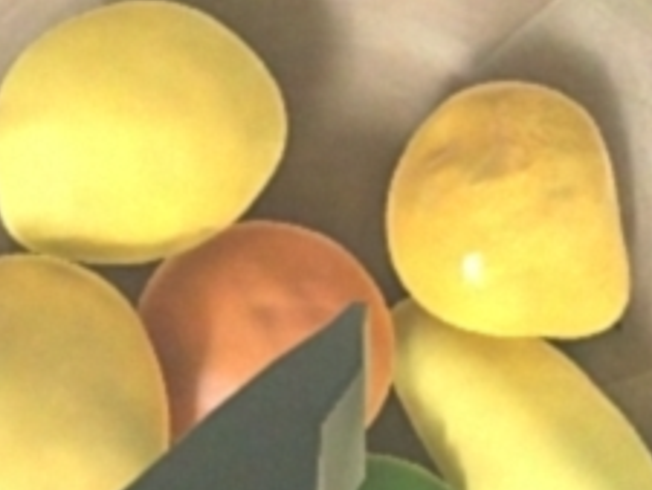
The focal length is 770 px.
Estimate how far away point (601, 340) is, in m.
0.26
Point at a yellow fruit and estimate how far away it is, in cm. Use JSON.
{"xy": [520, 187], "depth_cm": 19.3}
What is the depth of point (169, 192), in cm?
17.2
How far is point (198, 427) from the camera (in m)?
0.09
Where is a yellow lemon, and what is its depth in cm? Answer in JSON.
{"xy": [76, 123], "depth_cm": 16.1}
